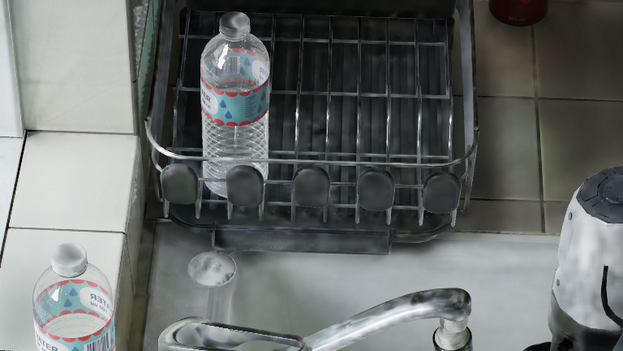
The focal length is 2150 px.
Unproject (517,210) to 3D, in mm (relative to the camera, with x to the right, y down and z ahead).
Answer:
(205, 35, 2142)

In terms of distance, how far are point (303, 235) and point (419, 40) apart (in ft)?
1.094

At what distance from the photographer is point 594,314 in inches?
71.79

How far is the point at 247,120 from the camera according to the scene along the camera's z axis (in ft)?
6.564

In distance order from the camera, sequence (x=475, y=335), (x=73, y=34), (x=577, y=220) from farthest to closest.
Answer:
(x=475, y=335)
(x=73, y=34)
(x=577, y=220)

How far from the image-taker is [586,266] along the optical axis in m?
1.783

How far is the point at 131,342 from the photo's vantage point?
2008mm

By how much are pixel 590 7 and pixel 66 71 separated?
25.47 inches

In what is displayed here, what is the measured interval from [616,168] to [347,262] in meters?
0.402

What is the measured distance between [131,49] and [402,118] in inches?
13.24

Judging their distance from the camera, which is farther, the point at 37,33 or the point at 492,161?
the point at 492,161

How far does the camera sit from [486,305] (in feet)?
7.021

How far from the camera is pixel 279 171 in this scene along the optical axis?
7.041ft

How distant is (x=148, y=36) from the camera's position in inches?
84.00

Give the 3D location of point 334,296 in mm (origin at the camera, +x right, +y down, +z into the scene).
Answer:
(23, 121, 2143)

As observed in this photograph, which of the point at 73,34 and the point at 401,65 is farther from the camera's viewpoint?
the point at 401,65

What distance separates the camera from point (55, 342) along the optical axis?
5.628 feet

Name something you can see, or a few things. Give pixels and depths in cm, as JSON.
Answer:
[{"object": "clear plastic bottle", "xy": [238, 66], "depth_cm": 196.1}, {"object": "black dish rack", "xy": [369, 184], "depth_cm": 199.3}]
